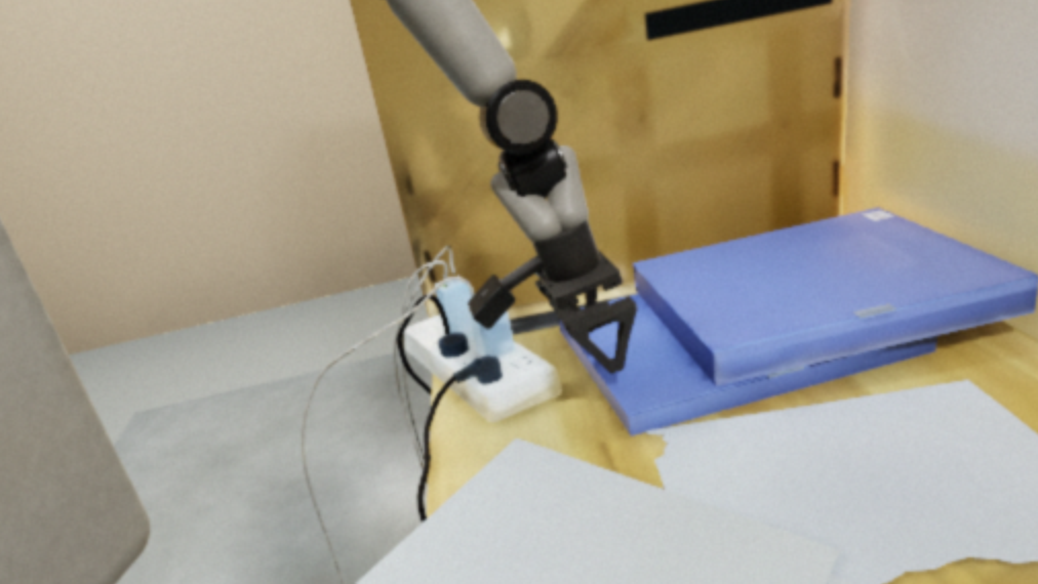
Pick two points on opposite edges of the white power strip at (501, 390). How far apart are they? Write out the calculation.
Real size ≈ 9.3 cm
Opposite edges: (475, 409), (546, 360)
Size in the image = √((546 - 475)² + (409 - 360)²) = 86 px
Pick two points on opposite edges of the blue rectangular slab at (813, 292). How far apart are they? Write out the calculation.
Real size ≈ 32.7 cm
Opposite edges: (664, 326), (986, 253)
Size in the image = √((986 - 664)² + (326 - 253)²) = 330 px
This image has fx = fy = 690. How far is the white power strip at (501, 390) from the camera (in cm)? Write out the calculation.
Distance from the camera = focal length · real size / size in the image = 690 · 9.3 / 86 = 74.6 cm
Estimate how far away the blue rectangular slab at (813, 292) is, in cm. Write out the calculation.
Distance from the camera = focal length · real size / size in the image = 690 · 32.7 / 330 = 68.4 cm
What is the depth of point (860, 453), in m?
0.568
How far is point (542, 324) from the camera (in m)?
0.894
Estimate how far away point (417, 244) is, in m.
0.926
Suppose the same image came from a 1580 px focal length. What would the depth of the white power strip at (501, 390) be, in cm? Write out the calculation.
Distance from the camera = focal length · real size / size in the image = 1580 · 9.3 / 86 = 170.9 cm
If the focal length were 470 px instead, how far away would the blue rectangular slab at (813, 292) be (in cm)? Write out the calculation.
Distance from the camera = focal length · real size / size in the image = 470 · 32.7 / 330 = 46.6 cm
